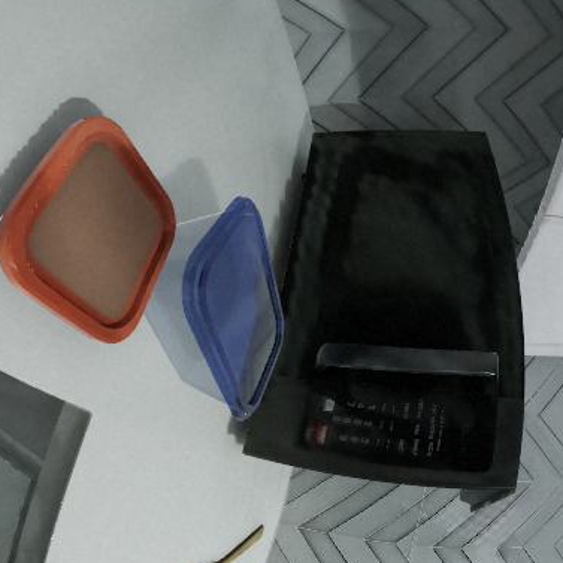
How distant is the spot at pixel column 483, row 405 from the black microwave at pixel column 357, row 282? Round it.
~21cm
Give the depth of the black microwave at pixel column 357, row 282 relative to the camera. Round it.
~43cm
Distance of the spot at pixel column 348, row 393 relative to the spot at pixel column 538, row 17? Round it.
~67cm
Is the orange-rimmed container at pixel column 67, row 211 nearer to the point the photo was taken from than the spot at pixel column 145, row 6? Return a boolean.
True
